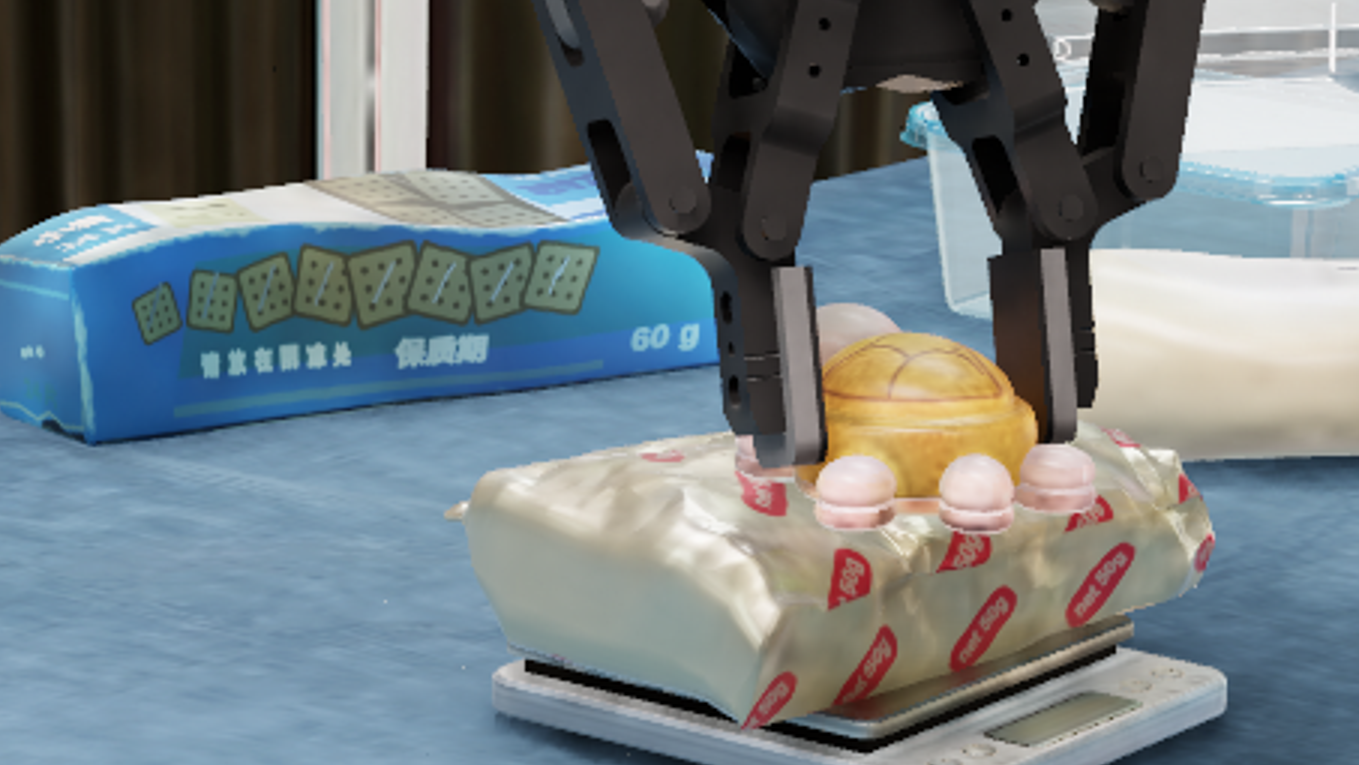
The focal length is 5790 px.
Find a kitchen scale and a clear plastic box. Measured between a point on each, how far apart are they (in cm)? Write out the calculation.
Kitchen scale: pixel (1072, 718), depth ≈ 119.9 cm
Clear plastic box: pixel (1276, 19), depth ≈ 153.6 cm
Difference across the image ≈ 18.7 cm
Depth difference = 153.6 - 119.9 = 33.7 cm
Straight-line distance = sqrt(difference across the image^2 + depth difference^2) = sqrt(18.7^2 + 33.7^2) = 38.5 cm
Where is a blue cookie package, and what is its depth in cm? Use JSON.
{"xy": [316, 289], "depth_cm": 145.4}
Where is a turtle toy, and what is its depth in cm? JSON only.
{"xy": [889, 460], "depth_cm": 109.0}
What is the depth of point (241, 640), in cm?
127.1
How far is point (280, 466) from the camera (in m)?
1.412
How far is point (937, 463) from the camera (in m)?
1.089
